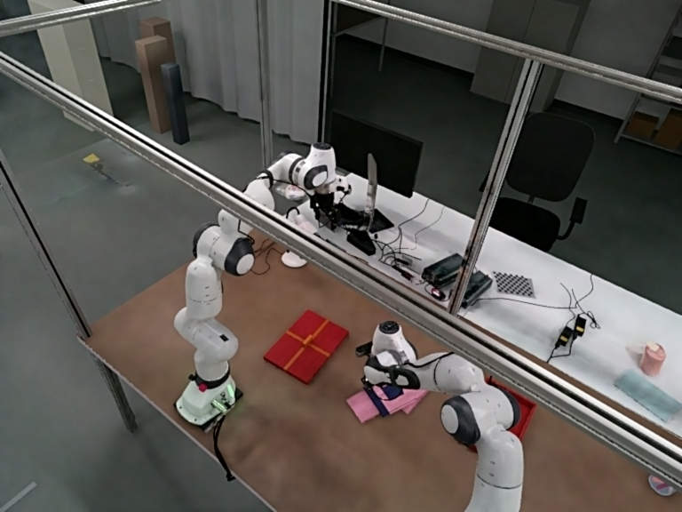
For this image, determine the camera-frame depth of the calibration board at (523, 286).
8.2 feet.
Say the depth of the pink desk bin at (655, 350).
6.9 feet.
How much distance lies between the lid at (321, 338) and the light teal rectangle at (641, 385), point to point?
4.5 feet.
